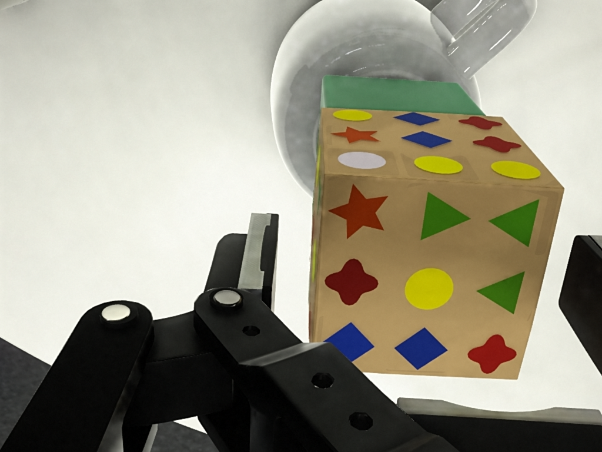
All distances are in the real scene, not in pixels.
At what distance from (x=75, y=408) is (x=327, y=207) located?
7.2cm

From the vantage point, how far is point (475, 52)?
0.244 metres

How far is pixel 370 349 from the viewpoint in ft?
0.527

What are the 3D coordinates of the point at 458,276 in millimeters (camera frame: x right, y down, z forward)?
(37, 12, 151)

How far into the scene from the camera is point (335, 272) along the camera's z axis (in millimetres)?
151

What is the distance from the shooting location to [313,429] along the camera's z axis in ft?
0.269

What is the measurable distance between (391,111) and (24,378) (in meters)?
1.336

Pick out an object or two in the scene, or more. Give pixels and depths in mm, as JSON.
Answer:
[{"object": "patterned cube", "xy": [398, 208], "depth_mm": 144}]

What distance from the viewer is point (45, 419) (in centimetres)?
8.8

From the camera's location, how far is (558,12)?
0.316 metres

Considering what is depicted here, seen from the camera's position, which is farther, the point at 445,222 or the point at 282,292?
the point at 282,292

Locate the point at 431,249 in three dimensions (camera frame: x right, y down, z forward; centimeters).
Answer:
(3.0, 0.5, 14.8)

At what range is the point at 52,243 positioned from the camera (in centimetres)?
37.5

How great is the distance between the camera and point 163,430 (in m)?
1.396

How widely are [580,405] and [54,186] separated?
0.355m

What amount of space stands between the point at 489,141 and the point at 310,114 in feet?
0.312

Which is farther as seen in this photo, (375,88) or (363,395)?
(375,88)

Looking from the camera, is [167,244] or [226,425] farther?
[167,244]
